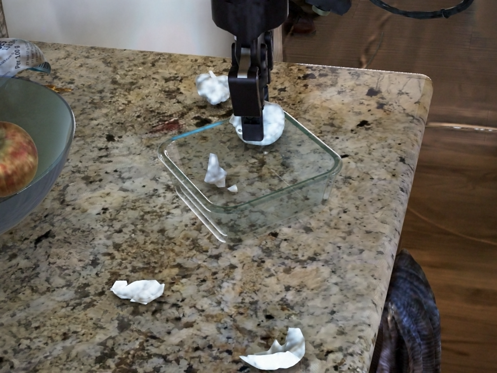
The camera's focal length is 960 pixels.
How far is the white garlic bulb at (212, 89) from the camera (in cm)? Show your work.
True size: about 4.5 cm
Opposite edges: (210, 70), (214, 104)
Size in the image = sqrt((214 - 210)^2 + (104 - 70)^2) = 34 px
Depth = focal length * true size / size in the image = 960 * 4.5 / 34 = 127.1 cm
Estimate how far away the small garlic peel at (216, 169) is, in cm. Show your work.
True size: about 2.4 cm
Opposite edges: (207, 168), (227, 172)
Size in the image = sqrt((227 - 207)^2 + (172 - 168)^2) = 20 px
Depth = focal length * true size / size in the image = 960 * 2.4 / 20 = 115.2 cm
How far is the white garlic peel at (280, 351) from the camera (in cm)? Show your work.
True size: about 5.2 cm
Opposite edges: (255, 366), (304, 338)
Size in the image = sqrt((304 - 255)^2 + (366 - 338)^2) = 56 px
Depth = focal length * true size / size in the image = 960 * 5.2 / 56 = 89.1 cm
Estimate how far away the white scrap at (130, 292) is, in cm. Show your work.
True size: about 4.9 cm
Opposite edges: (113, 292), (162, 292)
Size in the image = 162 - 113 = 49 px
Depth = focal length * true size / size in the image = 960 * 4.9 / 49 = 96.0 cm
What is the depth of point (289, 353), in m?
0.837
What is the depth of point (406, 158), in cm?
112.6
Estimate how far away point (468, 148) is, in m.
2.776
